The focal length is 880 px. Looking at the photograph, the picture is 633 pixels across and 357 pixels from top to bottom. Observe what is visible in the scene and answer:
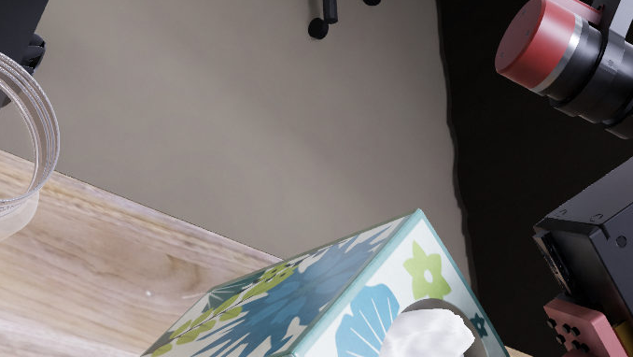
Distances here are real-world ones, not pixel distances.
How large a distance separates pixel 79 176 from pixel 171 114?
0.31 metres

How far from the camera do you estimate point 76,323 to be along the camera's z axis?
21.72 inches

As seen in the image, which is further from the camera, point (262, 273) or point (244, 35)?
point (244, 35)

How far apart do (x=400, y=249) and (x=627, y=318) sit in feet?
0.30

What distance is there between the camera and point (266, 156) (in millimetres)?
2134

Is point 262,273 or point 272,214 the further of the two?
point 272,214

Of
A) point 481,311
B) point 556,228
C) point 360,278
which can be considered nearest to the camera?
point 360,278

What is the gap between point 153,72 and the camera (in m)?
1.95

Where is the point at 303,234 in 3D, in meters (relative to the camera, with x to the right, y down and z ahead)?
(-0.031, 0.135, 2.136)

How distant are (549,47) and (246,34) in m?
1.68

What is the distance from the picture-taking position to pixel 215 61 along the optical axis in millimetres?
2115

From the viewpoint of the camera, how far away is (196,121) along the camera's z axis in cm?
199.3

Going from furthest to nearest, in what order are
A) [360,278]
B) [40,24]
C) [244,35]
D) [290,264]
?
1. [244,35]
2. [40,24]
3. [290,264]
4. [360,278]

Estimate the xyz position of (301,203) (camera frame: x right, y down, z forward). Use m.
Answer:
(-0.038, 0.061, 2.170)

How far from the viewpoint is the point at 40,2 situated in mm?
1366

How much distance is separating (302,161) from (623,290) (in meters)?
1.91

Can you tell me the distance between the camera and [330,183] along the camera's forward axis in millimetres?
2289

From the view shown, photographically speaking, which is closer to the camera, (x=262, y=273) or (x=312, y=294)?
(x=312, y=294)

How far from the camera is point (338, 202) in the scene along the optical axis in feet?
7.50

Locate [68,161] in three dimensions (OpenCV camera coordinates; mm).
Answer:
(-476, -33, 1687)

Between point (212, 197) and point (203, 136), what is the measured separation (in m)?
0.15

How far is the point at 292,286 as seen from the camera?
36.8 centimetres

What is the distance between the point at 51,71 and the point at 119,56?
19.0cm
